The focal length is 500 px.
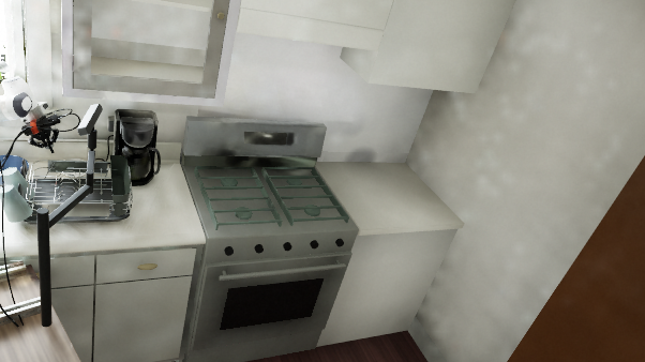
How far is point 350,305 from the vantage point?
9.343 feet

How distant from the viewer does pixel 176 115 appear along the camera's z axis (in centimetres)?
245.0

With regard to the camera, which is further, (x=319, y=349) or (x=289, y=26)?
(x=319, y=349)

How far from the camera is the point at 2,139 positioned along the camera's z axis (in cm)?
218.3

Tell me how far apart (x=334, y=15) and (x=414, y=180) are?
4.241 ft

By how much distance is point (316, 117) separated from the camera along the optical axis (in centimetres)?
279.3

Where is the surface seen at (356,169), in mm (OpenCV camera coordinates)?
(204, -68, 3006)

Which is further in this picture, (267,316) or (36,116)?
(267,316)

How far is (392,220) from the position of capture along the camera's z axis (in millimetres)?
2626

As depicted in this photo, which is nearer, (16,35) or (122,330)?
(16,35)

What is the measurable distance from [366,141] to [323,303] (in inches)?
39.99

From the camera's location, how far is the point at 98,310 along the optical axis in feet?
6.95

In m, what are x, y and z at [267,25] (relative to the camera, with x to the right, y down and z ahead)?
(-0.224, -0.634, 2.022)

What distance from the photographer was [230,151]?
8.439ft

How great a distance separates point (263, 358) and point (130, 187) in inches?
50.44

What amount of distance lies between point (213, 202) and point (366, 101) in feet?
3.59

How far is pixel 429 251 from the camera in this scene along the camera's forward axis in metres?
2.85
